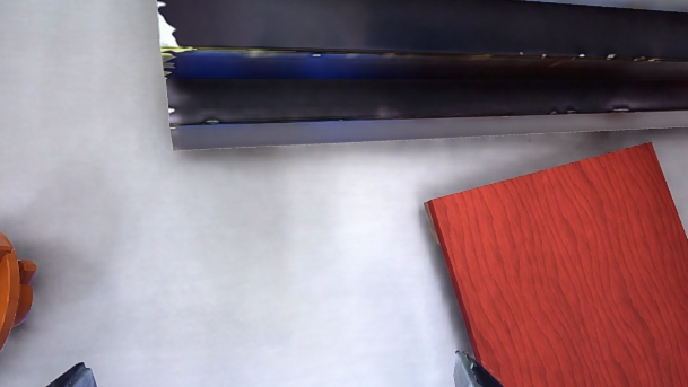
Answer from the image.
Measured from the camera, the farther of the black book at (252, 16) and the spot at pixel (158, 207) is the spot at pixel (158, 207).
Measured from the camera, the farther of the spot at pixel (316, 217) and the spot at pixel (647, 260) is the spot at pixel (647, 260).
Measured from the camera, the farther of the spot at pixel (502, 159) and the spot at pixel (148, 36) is the spot at pixel (502, 159).
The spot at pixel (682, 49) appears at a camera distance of 187 millimetres.
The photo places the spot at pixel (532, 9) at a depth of 164 millimetres.
